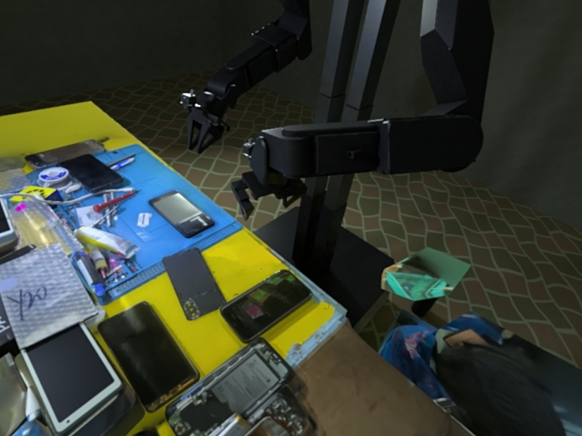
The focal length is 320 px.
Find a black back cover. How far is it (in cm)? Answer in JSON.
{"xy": [190, 270], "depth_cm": 62.2}
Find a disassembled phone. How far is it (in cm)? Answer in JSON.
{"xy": [251, 373], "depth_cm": 47.9}
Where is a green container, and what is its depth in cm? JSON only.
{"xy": [418, 275], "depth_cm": 132.1}
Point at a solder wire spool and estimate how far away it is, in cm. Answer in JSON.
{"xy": [57, 179], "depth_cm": 72.8}
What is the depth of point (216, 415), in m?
0.432
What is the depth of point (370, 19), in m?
0.717
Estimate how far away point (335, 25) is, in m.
0.776
